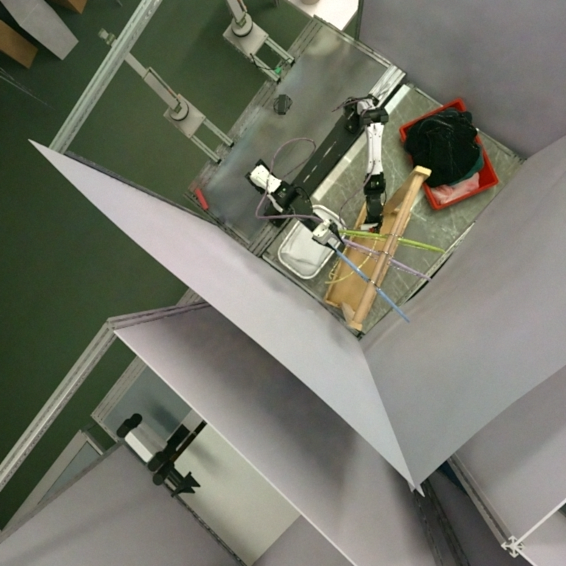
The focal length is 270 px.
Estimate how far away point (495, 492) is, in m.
0.602
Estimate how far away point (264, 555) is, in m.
1.545
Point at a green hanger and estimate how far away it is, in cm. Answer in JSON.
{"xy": [426, 246], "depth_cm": 94.0}
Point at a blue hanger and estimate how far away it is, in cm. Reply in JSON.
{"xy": [393, 304], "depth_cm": 96.2}
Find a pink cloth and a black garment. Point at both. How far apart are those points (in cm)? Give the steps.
Pink cloth: pixel (466, 185), depth ≈ 127.0 cm
Black garment: pixel (443, 135), depth ≈ 117.9 cm
Gap in the image plane ≈ 24.0 cm
Depth gap = 127.0 - 117.9 = 9.1 cm
Straight-line distance = √(gap in the image plane² + depth gap²) = √(24.0² + 9.1²) = 25.7 cm
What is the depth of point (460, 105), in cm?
126.9
